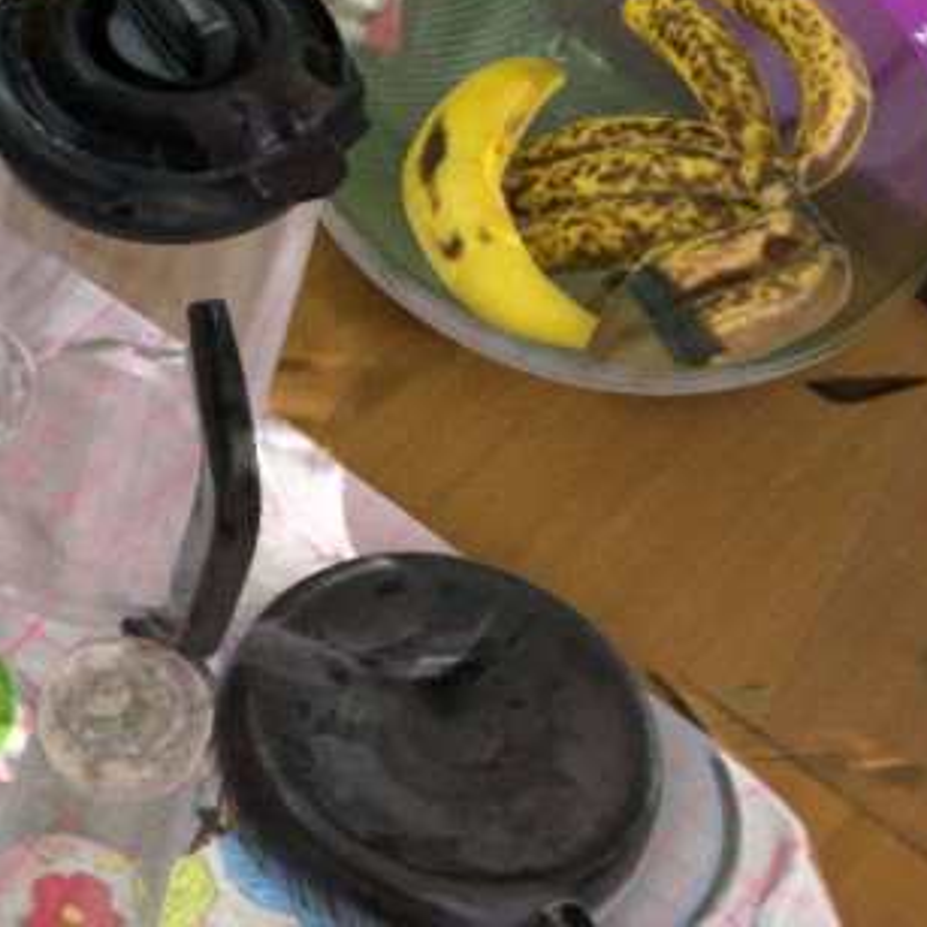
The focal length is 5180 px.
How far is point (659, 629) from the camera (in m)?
2.09
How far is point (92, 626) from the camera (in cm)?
205.3
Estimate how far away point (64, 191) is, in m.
1.88
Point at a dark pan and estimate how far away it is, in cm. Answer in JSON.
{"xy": [499, 753], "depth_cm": 200.1}
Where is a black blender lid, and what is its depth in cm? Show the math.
Position in the image: (224, 55)
Opposite edges: (0, 159), (331, 9)
Size in the image = sqrt((331 - 0)^2 + (159 - 9)^2) = 363 px
Real size ≈ 14.1 cm
Distance from the camera = focal length * real size / size in the image = 5180 * 14.1 / 363 = 201.2 cm
